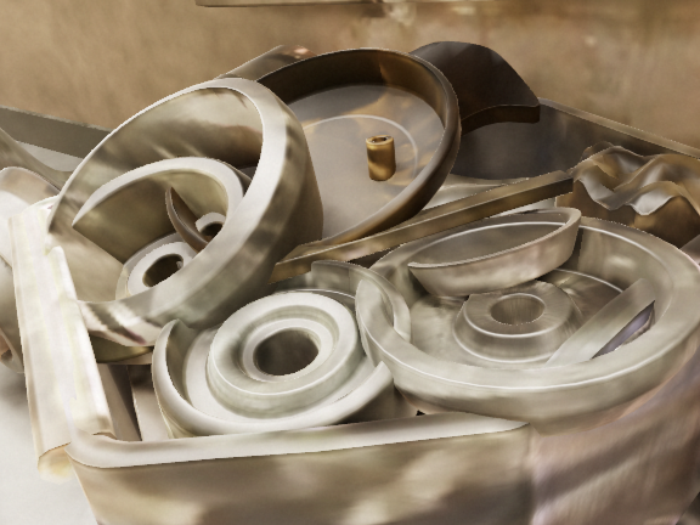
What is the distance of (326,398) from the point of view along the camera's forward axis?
164 millimetres

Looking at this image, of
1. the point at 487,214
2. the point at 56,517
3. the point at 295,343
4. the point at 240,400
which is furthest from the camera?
the point at 56,517

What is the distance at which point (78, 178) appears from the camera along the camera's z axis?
24.1 cm

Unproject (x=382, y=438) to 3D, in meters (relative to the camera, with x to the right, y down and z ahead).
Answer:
(0.007, 0.038, 0.142)

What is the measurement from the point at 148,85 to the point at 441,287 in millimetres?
528

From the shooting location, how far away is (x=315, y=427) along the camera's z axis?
150mm

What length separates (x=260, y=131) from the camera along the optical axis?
23.3 centimetres

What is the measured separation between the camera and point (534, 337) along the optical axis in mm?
161

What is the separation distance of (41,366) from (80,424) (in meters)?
0.027

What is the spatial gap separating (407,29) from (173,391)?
326 mm

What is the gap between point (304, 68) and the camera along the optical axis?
27.2cm

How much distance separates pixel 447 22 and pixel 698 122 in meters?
0.157

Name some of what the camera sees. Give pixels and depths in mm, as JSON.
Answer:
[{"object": "crumpled brown metal scrap", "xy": [643, 193], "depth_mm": 223}, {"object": "curved metal component", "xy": [491, 271], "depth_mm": 178}]

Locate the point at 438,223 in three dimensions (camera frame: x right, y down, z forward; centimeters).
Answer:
(2.7, -1.2, 20.6)

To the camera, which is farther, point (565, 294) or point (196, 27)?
point (196, 27)

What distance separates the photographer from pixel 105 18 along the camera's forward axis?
0.640m

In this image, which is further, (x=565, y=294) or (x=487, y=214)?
(x=487, y=214)

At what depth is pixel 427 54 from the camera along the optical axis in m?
0.307
